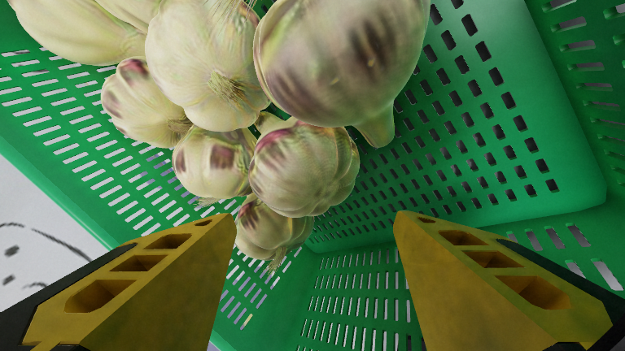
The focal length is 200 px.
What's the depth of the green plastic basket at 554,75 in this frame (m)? 0.076m.
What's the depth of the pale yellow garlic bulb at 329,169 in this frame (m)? 0.090m.
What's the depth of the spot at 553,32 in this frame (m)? 0.067m.
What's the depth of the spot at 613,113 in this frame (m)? 0.065m.
